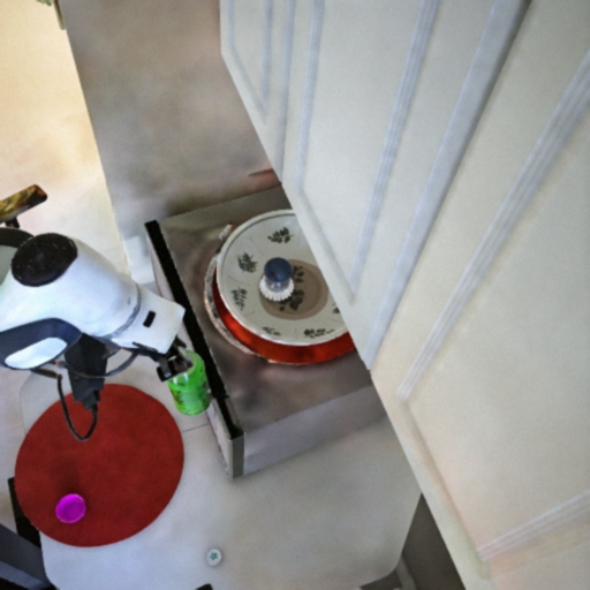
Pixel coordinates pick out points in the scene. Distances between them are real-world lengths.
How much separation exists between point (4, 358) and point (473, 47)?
0.570 m

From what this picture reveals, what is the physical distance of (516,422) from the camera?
0.473m

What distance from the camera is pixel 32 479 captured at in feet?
4.393

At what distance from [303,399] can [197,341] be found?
0.246 meters

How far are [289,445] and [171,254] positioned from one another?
0.501 metres

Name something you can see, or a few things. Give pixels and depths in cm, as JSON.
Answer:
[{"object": "round placemat", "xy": [209, 273], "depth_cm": 130.6}, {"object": "magenta cup", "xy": [69, 504], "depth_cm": 131.3}]

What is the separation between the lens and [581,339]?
37.9 cm

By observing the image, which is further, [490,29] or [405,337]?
[405,337]

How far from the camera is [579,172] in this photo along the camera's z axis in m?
0.346

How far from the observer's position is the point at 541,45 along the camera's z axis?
0.350 metres

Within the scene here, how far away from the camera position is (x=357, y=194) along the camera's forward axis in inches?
25.84

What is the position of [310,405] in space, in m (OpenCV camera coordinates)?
(0.030, 0.214, 1.169)

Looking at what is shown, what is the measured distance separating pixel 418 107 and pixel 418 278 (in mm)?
163

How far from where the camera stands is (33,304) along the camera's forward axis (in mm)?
647

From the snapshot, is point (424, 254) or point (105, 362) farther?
point (105, 362)

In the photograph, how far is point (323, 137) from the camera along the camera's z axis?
0.713 meters

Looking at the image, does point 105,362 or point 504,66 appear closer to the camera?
point 504,66

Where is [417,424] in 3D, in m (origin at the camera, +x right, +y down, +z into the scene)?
(0.136, 0.144, 0.666)
